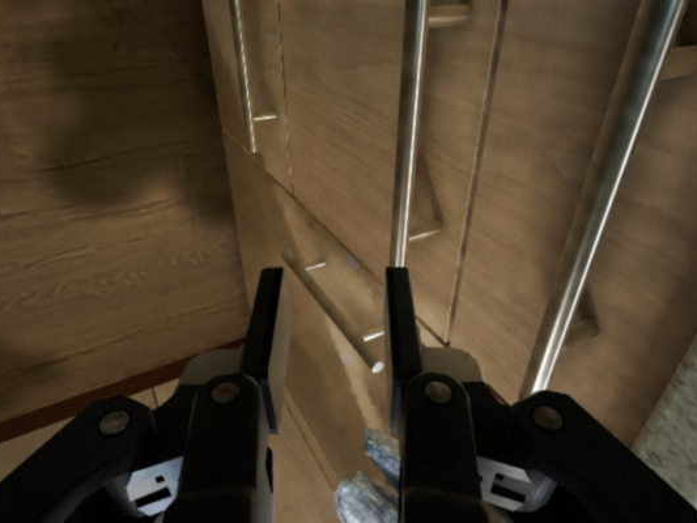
is the metal bar handle at (246,71) nearer to camera compared to point (629,55) Answer: No.
is point (596,434) nearer to camera compared to point (654,117) Answer: Yes.
is point (525,15) nearer to camera compared to point (236,381) Answer: No.
